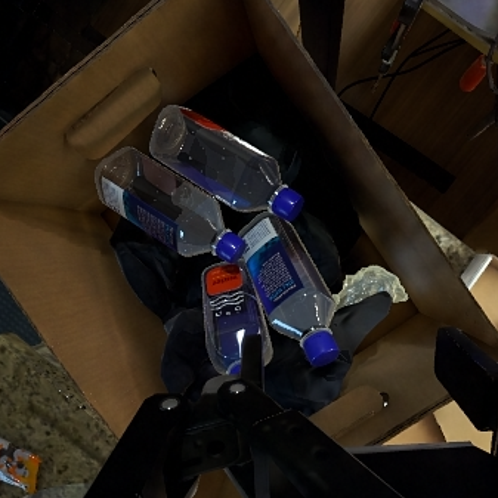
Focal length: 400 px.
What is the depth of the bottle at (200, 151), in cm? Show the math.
True size ≈ 15.2 cm
Edges: (155, 124), (274, 196)
Size in pixels = √((274 - 155)² + (196 - 124)²) = 139 px
Distance = focal length · true size / size in pixels = 400 · 15.2 / 139 = 43.7 cm
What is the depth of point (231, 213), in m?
0.485
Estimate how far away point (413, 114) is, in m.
1.329
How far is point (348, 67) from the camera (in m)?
1.336
